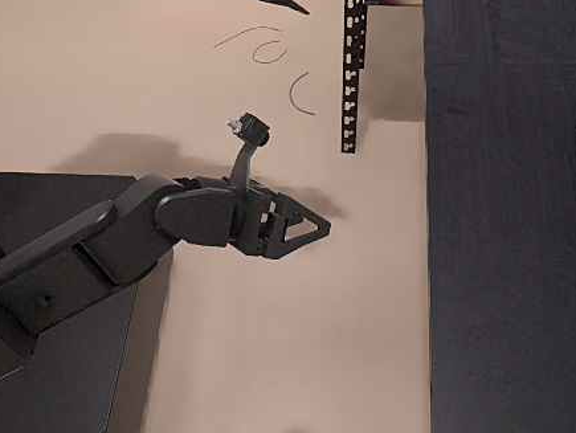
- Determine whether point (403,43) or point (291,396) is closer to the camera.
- Point (291,396).
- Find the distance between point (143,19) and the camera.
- Roughly 2.15 m.
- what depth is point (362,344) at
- Roughly 1.53 m.
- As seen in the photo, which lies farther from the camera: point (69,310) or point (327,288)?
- Point (327,288).
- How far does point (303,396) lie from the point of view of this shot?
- Roughly 1.47 m.
